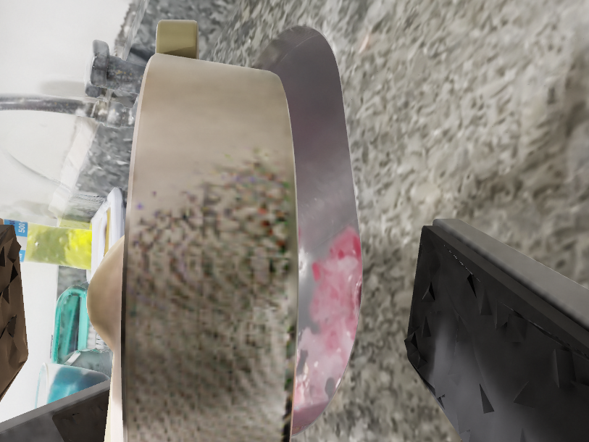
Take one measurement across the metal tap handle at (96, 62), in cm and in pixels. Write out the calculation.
Physical size ≈ 5.1 cm
Opposite edges: (92, 97), (100, 40)
Size in pixels = √((100 − 92)² + (97 − 40)²) = 58 px
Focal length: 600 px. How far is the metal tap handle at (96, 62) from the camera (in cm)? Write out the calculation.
Depth = focal length × physical size ÷ size in pixels = 600 × 5.1 ÷ 58 = 52.8 cm
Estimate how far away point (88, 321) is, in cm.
86.1
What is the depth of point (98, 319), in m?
0.080
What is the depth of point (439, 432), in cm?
26.0
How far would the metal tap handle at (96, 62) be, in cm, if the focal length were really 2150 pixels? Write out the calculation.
Depth = focal length × physical size ÷ size in pixels = 2150 × 5.1 ÷ 58 = 189.1 cm
